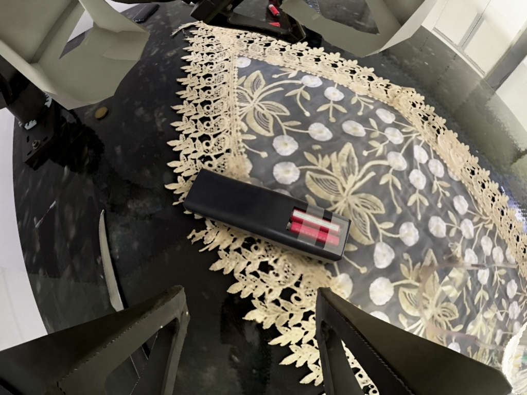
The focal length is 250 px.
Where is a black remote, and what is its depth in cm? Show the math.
Pixel: (204, 194)
Edge pixels: (190, 187), (346, 243)
Size in the image = √((346 − 190)² + (243 − 187)²) = 166 px
True size ≈ 14.6 cm
Distance from the camera = focal length × true size / size in the image = 250 × 14.6 / 166 = 22.0 cm
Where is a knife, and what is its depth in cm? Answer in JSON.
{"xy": [107, 267], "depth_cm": 20.3}
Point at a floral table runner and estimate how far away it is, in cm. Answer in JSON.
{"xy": [437, 279], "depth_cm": 20.8}
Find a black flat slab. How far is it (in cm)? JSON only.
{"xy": [151, 10], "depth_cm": 38.2}
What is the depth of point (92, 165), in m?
0.247
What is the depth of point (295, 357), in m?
0.182
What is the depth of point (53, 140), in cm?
25.2
